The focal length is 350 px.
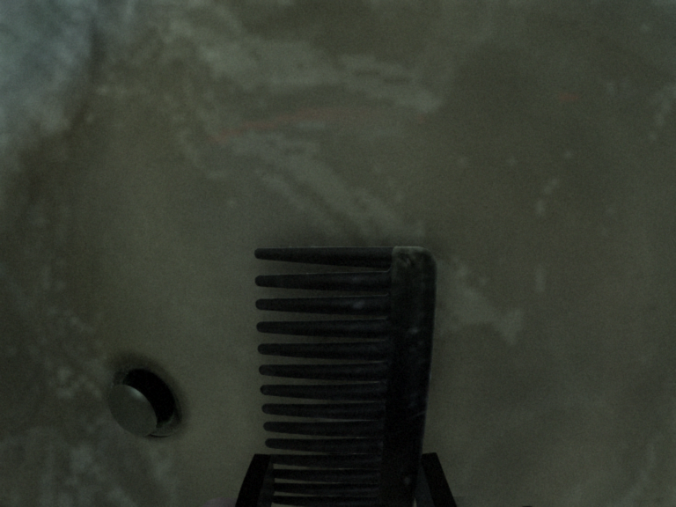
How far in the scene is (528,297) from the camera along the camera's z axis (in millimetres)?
133

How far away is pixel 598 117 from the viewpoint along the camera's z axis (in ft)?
0.311

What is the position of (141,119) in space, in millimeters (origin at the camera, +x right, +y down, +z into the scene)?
(-90, -61, 133)

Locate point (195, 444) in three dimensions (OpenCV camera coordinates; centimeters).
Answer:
(-8.7, 11.7, 17.8)

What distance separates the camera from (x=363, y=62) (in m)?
0.117

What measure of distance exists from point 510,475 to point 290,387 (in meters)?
0.132

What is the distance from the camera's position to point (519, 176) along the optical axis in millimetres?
121

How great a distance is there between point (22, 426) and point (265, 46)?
0.753ft

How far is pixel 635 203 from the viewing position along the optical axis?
9.9 cm

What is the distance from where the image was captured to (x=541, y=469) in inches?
5.32

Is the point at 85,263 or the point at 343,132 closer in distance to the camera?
the point at 343,132

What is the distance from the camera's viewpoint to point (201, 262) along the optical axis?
15.7cm

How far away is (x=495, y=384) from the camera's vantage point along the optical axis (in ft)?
0.473

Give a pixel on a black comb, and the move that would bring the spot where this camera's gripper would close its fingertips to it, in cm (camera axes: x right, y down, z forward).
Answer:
(399, 434), offset (2.0, -2.3, -1.1)

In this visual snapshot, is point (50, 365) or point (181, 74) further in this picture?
point (50, 365)

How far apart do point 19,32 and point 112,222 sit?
105 mm

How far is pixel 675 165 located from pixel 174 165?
0.207 metres

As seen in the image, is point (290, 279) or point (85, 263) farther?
point (85, 263)
